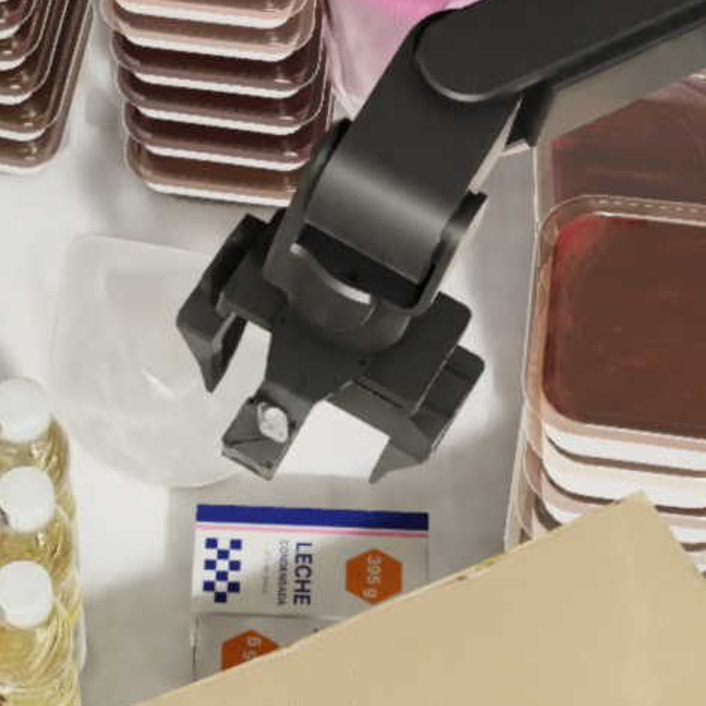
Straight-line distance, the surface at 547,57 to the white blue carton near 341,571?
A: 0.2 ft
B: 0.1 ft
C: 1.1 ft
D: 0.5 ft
C: 1.1 ft
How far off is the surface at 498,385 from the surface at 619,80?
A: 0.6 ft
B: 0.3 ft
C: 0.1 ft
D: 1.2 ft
D: 1.2 ft
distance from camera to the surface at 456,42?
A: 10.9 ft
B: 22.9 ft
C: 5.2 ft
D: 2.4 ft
C: 5.2 ft
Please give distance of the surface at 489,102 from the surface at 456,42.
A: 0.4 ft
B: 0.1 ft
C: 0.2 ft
B: 0.1 ft
